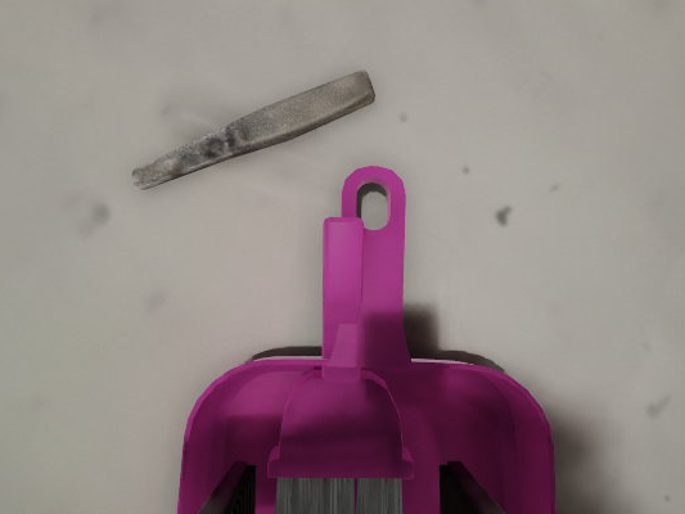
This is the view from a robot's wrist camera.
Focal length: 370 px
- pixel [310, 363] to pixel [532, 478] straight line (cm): 9.1
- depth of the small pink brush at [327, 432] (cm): 12.9
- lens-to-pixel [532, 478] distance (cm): 13.4
